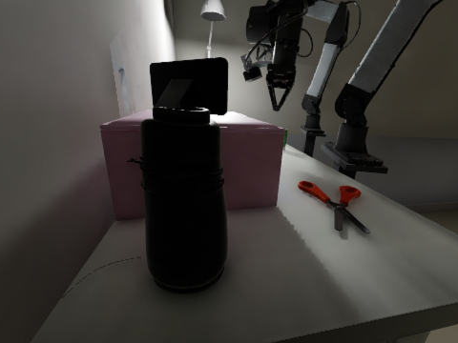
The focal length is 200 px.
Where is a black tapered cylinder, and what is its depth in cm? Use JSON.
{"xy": [173, 153], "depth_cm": 10.3}
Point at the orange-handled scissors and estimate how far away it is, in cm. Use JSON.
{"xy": [339, 208], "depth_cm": 24.3}
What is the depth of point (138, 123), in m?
0.184
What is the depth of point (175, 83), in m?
0.315
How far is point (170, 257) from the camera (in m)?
0.119
